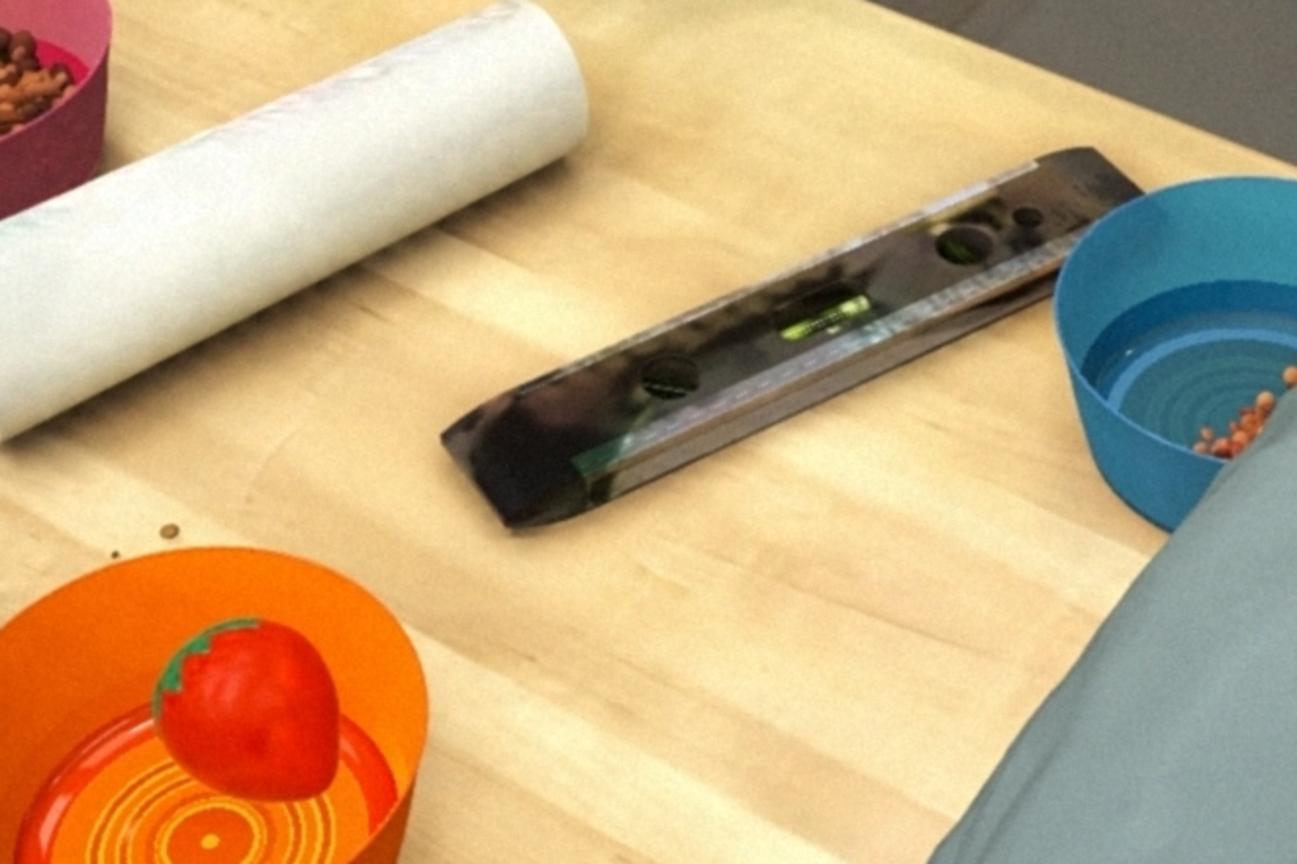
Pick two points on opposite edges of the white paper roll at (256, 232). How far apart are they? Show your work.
True size ≈ 5.4 cm
Opposite edges: (206, 131), (288, 295)
Size in pixels = √((288 - 206)² + (295 - 131)²) = 183 px
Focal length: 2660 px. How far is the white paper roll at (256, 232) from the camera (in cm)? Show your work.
Distance = focal length × true size / size in pixels = 2660 × 5.4 / 183 = 78.5 cm
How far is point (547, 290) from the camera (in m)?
0.819
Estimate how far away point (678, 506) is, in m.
0.754
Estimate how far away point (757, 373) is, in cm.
77.1
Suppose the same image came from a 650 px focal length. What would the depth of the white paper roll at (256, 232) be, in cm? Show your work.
Distance = focal length × true size / size in pixels = 650 × 5.4 / 183 = 19.2 cm
